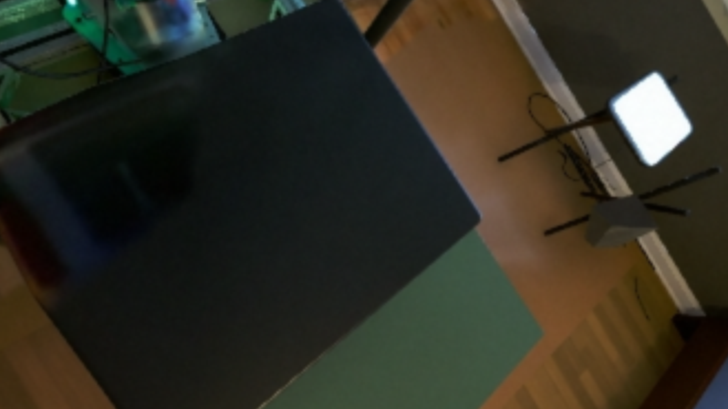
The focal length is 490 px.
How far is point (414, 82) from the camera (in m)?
1.978
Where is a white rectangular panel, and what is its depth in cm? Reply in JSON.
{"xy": [651, 122], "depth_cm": 149.8}
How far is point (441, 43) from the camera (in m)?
2.082
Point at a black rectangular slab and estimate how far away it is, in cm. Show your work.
Location: (271, 173)
Opposite edges: (135, 73), (324, 355)
Size in pixels = √((324 - 135)² + (355 - 73)²) = 339 px
Actual size ≈ 43.5 cm
Depth = focal length · actual size / size in pixels = 490 · 43.5 / 339 = 62.9 cm
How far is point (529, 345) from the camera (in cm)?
95.9
